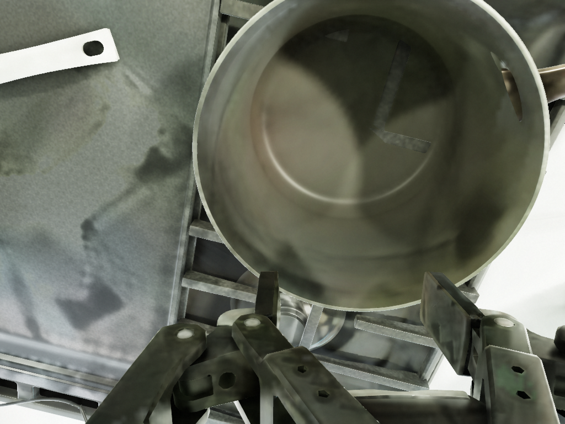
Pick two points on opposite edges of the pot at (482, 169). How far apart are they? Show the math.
Real size ~ 17.3 cm
Edges: (192, 155), (548, 155)
Apparent size = 548 - 192 = 356 px
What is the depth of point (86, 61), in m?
0.30
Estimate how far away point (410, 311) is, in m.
0.43
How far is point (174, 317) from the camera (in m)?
0.40
